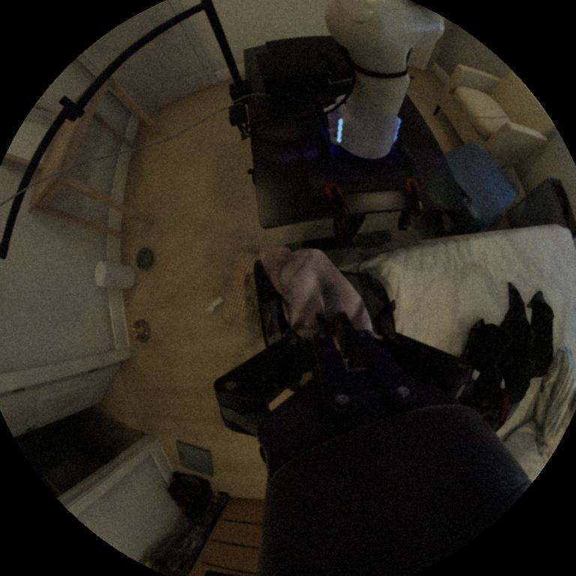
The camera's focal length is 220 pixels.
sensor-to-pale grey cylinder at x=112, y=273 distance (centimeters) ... 112.1
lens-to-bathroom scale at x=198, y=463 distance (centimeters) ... 121.4
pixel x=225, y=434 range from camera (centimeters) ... 122.8
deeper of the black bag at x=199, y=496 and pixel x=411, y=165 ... black bag at x=199, y=496
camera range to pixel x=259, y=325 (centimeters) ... 118.7
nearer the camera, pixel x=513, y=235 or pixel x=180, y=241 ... pixel x=513, y=235
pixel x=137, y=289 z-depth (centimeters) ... 135.4
